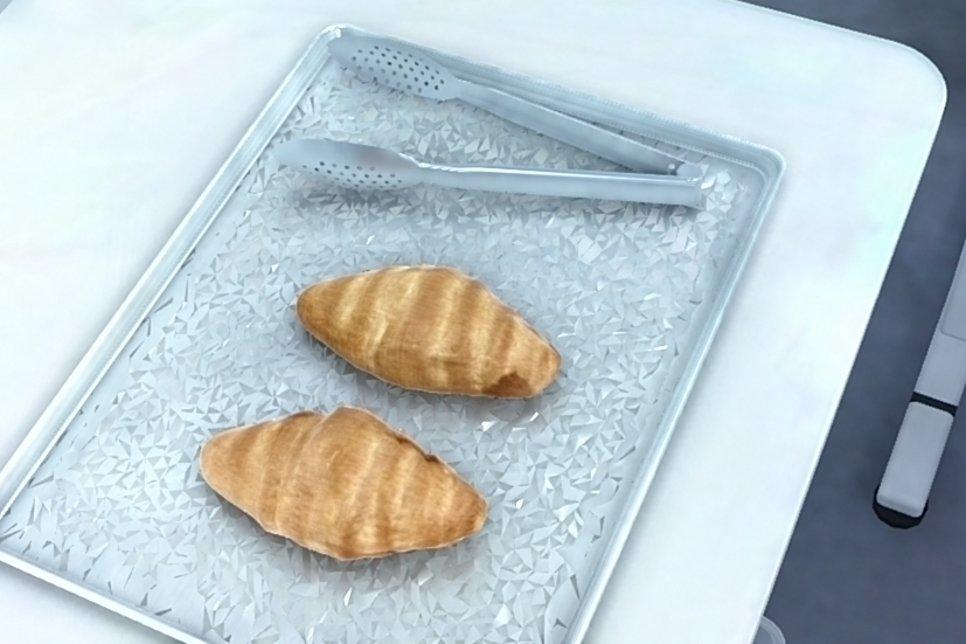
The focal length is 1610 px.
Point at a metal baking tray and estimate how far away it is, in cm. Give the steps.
Pixel: (753, 163)
Edges: (157, 255), (655, 472)
Apparent size = sqrt((655 - 157)^2 + (472 - 255)^2) = 543 px
True size ≈ 30.8 cm
Depth = focal length * true size / apparent size = 1610 * 30.8 / 543 = 91.3 cm
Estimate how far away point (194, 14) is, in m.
1.07
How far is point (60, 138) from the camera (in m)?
1.00
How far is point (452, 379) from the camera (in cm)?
84.1
